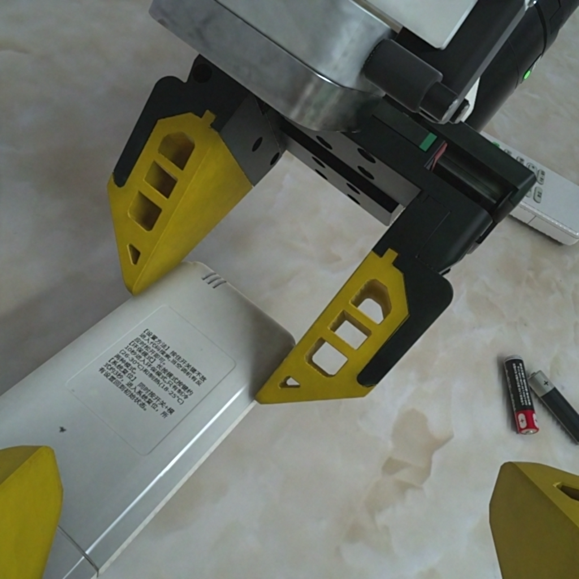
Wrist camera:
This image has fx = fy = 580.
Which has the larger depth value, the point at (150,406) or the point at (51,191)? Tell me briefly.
It's the point at (51,191).

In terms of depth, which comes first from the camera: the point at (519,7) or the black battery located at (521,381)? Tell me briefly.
The point at (519,7).

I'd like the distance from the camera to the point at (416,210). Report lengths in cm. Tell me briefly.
Around 15.3 cm.

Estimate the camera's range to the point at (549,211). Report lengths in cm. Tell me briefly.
The point at (549,211) sits about 38.4 cm away.

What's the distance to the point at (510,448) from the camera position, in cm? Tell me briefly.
29.3 cm, roughly.

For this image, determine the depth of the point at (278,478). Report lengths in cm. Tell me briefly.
Looks like 24.6 cm.

